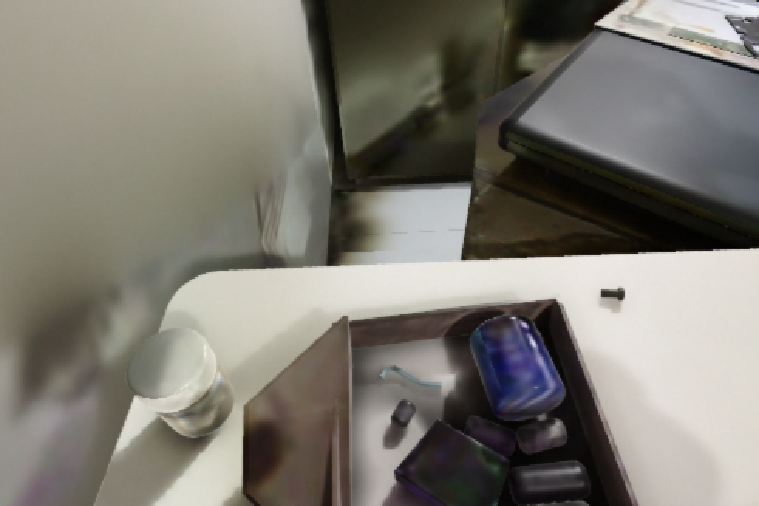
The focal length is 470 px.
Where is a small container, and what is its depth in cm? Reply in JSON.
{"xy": [194, 381], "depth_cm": 13.5}
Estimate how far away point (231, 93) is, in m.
0.551
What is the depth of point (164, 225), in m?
0.363
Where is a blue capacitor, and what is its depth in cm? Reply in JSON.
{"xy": [521, 378], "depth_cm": 13.6}
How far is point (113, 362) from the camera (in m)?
0.286
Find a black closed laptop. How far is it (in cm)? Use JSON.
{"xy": [744, 146], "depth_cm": 34.3}
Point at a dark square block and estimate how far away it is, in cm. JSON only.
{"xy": [445, 458], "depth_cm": 13.6}
